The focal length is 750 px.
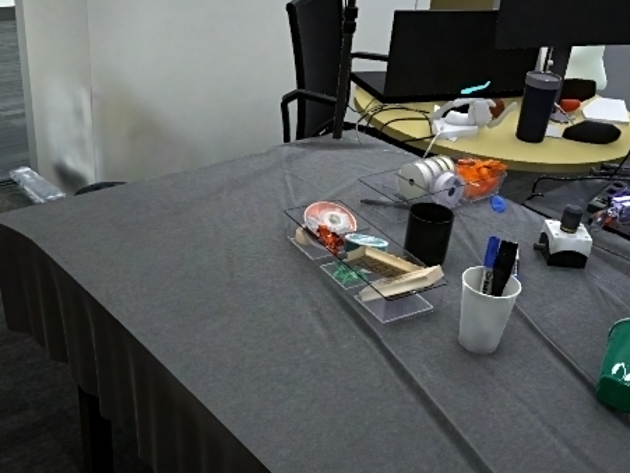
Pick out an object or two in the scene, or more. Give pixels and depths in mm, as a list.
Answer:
- green cup (629, 357): 1081 mm
- white spool (421, 175): 1579 mm
- white cup (486, 315): 1125 mm

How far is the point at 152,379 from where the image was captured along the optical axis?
3.690 ft

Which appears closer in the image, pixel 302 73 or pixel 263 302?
pixel 263 302

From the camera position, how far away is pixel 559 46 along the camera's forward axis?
2205 millimetres

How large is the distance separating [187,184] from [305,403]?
2.334ft

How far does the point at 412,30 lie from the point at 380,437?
147.4 cm

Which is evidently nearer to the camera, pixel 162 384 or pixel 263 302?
pixel 162 384

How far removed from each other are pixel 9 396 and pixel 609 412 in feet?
5.191

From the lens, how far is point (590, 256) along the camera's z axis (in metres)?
1.479

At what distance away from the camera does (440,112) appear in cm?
205.8

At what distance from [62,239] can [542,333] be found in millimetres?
850

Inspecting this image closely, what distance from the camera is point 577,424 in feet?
3.436

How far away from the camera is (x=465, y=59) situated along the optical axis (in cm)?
228.9

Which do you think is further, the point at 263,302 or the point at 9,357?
the point at 9,357

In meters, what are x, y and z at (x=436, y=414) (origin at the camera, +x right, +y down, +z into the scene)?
(0.166, 0.244, 1.034)

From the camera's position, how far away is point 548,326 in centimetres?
125.2

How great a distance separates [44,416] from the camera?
1.977 m

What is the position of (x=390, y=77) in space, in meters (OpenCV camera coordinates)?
(0.222, -0.467, 2.219)
